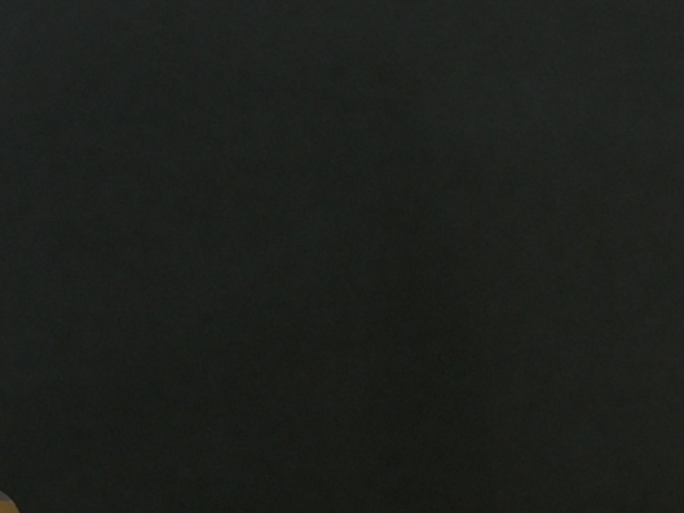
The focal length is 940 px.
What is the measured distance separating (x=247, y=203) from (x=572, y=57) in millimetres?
39

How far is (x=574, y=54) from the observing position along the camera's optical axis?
0.341 feet

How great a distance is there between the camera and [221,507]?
83 mm

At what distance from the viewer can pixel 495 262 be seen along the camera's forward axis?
0.310ft

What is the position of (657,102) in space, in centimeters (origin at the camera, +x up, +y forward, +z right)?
(1.6, 10.3, 3.3)

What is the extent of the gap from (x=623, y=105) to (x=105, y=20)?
0.06 metres

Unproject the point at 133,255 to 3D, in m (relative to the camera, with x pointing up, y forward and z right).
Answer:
(0.000, 0.091, -0.020)

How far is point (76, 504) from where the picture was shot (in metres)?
0.08

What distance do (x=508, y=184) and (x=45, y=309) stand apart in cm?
4.8

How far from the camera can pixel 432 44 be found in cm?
10.3

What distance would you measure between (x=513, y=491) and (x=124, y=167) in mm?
49

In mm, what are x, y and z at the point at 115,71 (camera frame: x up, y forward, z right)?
(19, 97, -24)

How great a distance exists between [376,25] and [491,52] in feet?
0.04

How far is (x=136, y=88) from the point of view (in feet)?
0.32

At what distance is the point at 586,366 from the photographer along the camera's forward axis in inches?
3.62

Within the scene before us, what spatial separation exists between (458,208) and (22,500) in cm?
5.0

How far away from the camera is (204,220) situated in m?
0.09

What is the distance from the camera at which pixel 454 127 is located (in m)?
0.10
